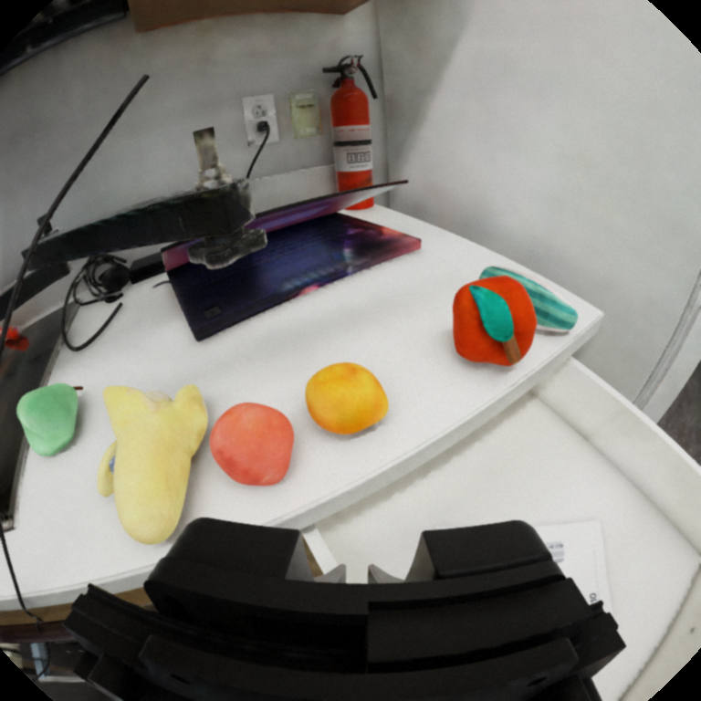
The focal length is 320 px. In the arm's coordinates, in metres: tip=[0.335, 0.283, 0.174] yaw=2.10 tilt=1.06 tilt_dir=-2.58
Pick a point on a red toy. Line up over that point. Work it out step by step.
Red toy: at (256, 457)
Going straight down, the gripper lands at: (366, 599)
Error right in the image ≈ -0.059 m
Error up in the image ≈ 0.061 m
Image right, in the arm's axes = (cos(yaw), sin(yaw)) = (cos(2.10), sin(2.10)) = (-0.505, 0.863)
Image up, in the arm's axes = (-sin(yaw), cos(yaw)) = (-0.863, -0.505)
Move = error right × image right + error up × image up = -0.059 × (-0.505, 0.863) + 0.061 × (-0.863, -0.505) = (-0.023, -0.082) m
Goal = tip + move = (0.335, 0.283) + (-0.023, -0.082) = (0.312, 0.201) m
Distance to move = √((-0.023)² + (-0.082)²) = 0.085 m
Lined up already (within 0.02 m)? 0.085 ≥ 0.02, so no
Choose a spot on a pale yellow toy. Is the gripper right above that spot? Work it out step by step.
Pale yellow toy: at (150, 475)
Going straight down, the gripper lands at: (366, 599)
Error right in the image ≈ -0.118 m
Error up in the image ≈ 0.036 m
Image right, in the arm's axes = (cos(yaw), sin(yaw)) = (cos(2.10), sin(2.10)) = (-0.505, 0.863)
Image up, in the arm's axes = (-sin(yaw), cos(yaw)) = (-0.863, -0.505)
Move = error right × image right + error up × image up = -0.118 × (-0.505, 0.863) + 0.036 × (-0.863, -0.505) = (0.029, -0.120) m
Goal = tip + move = (0.335, 0.283) + (0.029, -0.120) = (0.364, 0.163) m
Distance to move = √(0.029² + (-0.120)²) = 0.123 m
Lined up (within 0.02 m)? 0.123 ≥ 0.02, so no
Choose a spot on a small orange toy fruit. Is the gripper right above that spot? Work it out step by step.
Small orange toy fruit: at (365, 402)
Going straight down, the gripper lands at: (366, 599)
Error right in the image ≈ 0.005 m
Error up in the image ≈ 0.105 m
Image right, in the arm's axes = (cos(yaw), sin(yaw)) = (cos(2.10), sin(2.10)) = (-0.505, 0.863)
Image up, in the arm's axes = (-sin(yaw), cos(yaw)) = (-0.863, -0.505)
Move = error right × image right + error up × image up = 0.005 × (-0.505, 0.863) + 0.105 × (-0.863, -0.505) = (-0.093, -0.049) m
Goal = tip + move = (0.335, 0.283) + (-0.093, -0.049) = (0.242, 0.234) m
Distance to move = √((-0.093)² + (-0.049)²) = 0.105 m
Lined up (within 0.02 m)? 0.105 ≥ 0.02, so no
